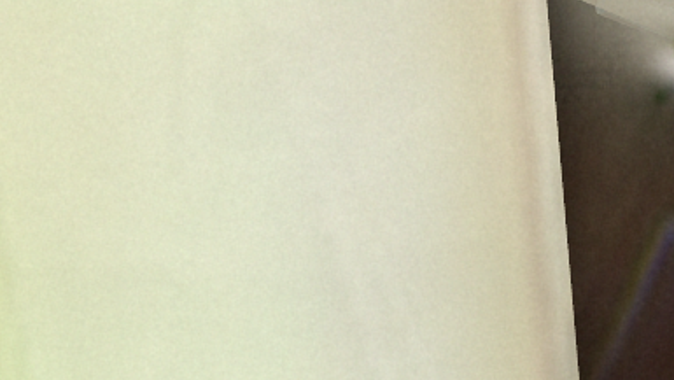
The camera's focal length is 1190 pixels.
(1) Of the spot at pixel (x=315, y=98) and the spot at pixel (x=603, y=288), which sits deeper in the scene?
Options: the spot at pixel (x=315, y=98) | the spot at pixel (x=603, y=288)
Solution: the spot at pixel (x=603, y=288)
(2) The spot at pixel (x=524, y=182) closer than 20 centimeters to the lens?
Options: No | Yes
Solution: Yes
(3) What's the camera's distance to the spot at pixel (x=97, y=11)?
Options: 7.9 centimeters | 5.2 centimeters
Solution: 7.9 centimeters
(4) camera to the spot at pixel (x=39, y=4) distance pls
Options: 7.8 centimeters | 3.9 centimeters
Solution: 7.8 centimeters
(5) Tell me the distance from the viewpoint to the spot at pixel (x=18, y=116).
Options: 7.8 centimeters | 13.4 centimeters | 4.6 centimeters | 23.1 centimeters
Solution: 7.8 centimeters
